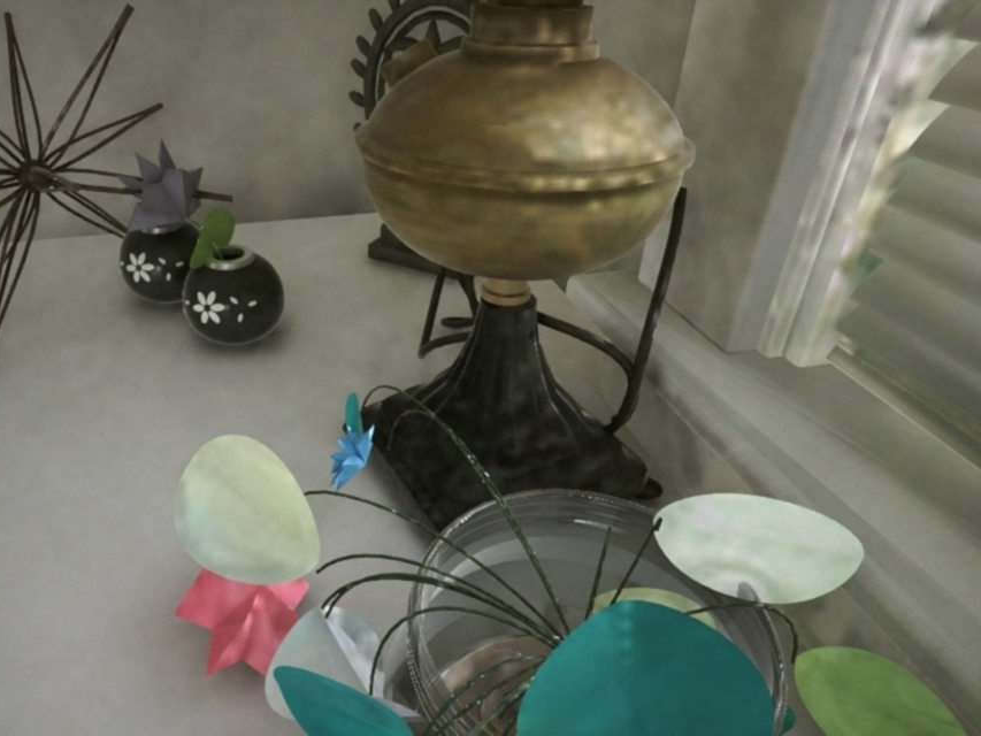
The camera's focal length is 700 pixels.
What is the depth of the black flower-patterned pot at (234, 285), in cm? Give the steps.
Real size ≈ 15.3 cm
Edge pixels: (134, 153), (260, 338)
Size in pixels = sqrt((260 - 134)^2 + (338 - 153)^2) = 224 px
Depth = focal length * real size / size in pixels = 700 * 15.3 / 224 = 47.8 cm
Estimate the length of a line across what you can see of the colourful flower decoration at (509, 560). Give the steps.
Real size ≈ 19.0 cm
Edge pixels: (195, 560), (861, 560)
Size in pixels = 861 - 195 = 666 px
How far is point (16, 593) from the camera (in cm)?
30.8
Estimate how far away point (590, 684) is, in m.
0.12
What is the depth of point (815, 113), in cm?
27.7
